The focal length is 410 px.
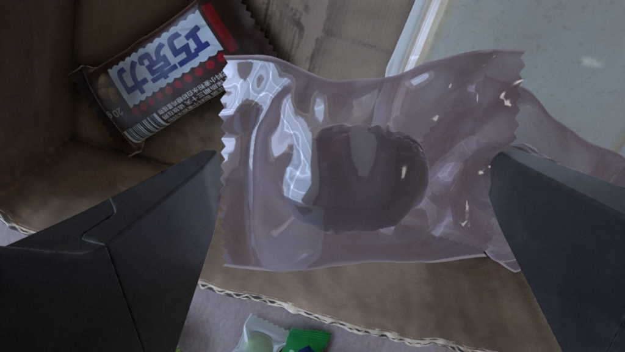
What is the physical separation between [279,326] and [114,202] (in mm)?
187

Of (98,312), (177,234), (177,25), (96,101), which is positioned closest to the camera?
(98,312)

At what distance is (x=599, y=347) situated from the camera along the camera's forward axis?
0.072m

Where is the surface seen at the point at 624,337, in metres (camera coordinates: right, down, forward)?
(0.051, 0.026, 0.067)

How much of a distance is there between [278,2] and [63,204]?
0.114 meters

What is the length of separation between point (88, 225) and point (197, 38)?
103mm

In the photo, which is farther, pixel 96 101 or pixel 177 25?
pixel 96 101

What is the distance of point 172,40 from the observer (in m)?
0.151

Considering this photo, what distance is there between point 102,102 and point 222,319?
14.1cm

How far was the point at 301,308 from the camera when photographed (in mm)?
152

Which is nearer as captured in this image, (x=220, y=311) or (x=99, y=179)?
(x=99, y=179)

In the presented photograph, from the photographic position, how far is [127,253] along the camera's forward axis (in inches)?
2.55

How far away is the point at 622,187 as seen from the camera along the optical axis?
2.99 inches

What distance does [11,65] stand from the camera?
14.6 centimetres

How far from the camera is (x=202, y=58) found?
0.152 m

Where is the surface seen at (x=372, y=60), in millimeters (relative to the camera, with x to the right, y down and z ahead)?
(24, -47, 166)

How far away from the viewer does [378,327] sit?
6.05 inches
